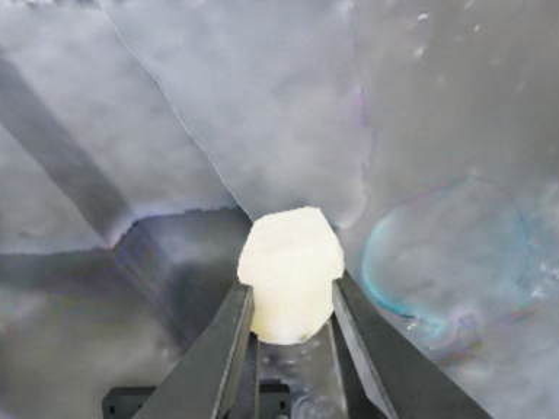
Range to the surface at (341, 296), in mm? The depth of the surface at (341, 296) is 73 millimeters.
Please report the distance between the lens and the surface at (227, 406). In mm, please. The distance between the lens and the surface at (227, 406) is 49 millimeters.
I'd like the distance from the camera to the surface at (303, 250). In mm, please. Along the camera's viewing axis, the surface at (303, 250) is 81 millimeters out.
